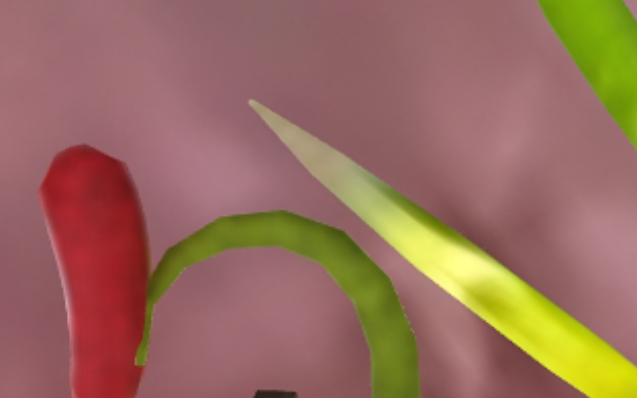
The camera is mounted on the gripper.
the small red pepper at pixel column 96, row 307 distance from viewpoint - 18.8cm.
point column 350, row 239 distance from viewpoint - 18.8cm.
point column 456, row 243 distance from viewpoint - 18.0cm.
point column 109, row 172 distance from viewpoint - 18.8cm.
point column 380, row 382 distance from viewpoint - 18.5cm.
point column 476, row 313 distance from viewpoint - 18.4cm.
